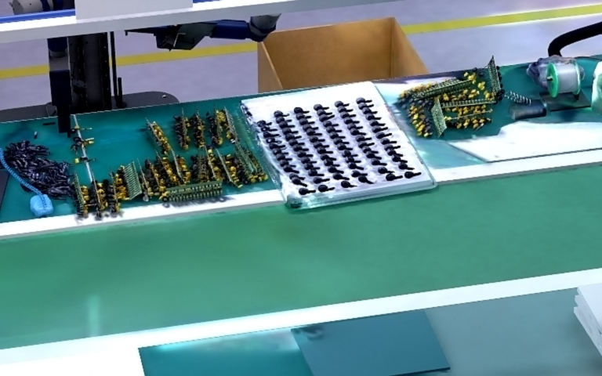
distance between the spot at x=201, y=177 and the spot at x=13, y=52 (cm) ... 211
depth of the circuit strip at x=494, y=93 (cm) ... 453
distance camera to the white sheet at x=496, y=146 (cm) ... 434
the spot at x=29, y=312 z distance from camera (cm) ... 386
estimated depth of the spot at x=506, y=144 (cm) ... 435
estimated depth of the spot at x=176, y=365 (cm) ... 371
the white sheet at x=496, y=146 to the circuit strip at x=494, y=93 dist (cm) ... 22
